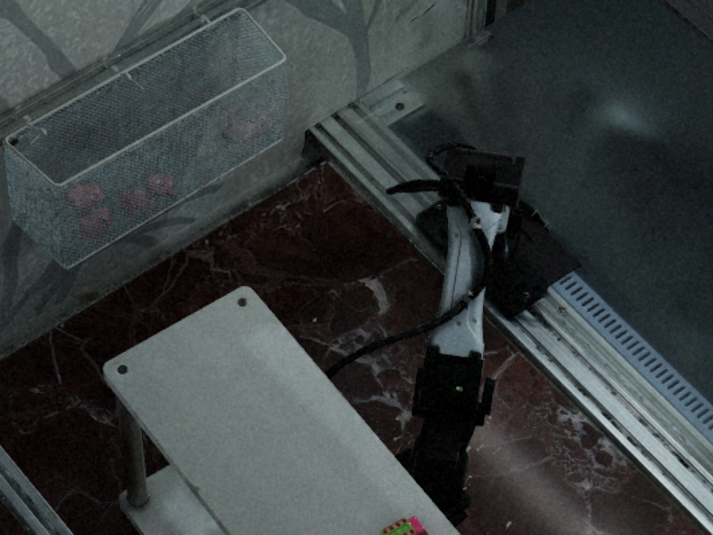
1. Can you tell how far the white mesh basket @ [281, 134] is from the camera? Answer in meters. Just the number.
2.85
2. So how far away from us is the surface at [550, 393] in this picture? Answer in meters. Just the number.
2.87
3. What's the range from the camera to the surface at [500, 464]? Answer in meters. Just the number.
2.80
